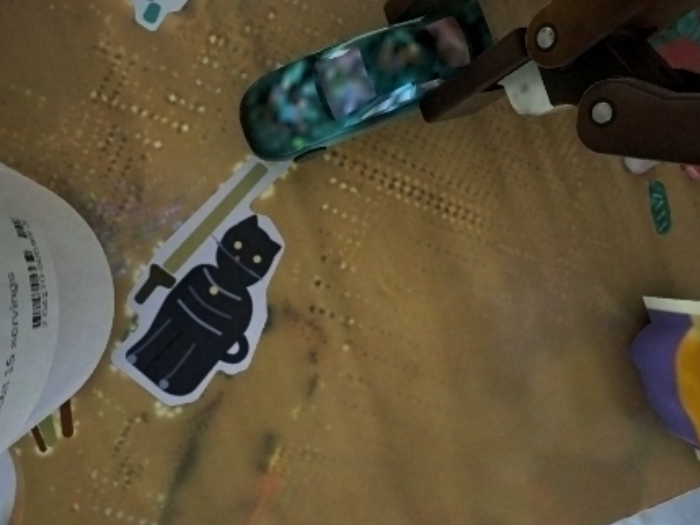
[request] I want to know how far the spot at pixel column 568, row 478 is from the camera. Roughly is fine.
[reply] 20 centimeters.
[request] Is the spot at pixel column 147, row 375 less than 10 centimeters out from the lens? True or false?
[reply] False.
[request] Along the viewing direction, how far away is the spot at pixel column 413, row 116? Roughly is fine.
[reply] 19 centimeters.
[request] Quick one: depth of the spot at pixel column 178, row 295? Roughly is fine.
[reply] 18 centimeters.
[request] Can you tell how far the spot at pixel column 645, row 260 is from the camera? Roughly is fine.
[reply] 20 centimeters.
[request] For this image, determine the depth of the spot at pixel column 128, row 370. Roughly is fine.
[reply] 18 centimeters.
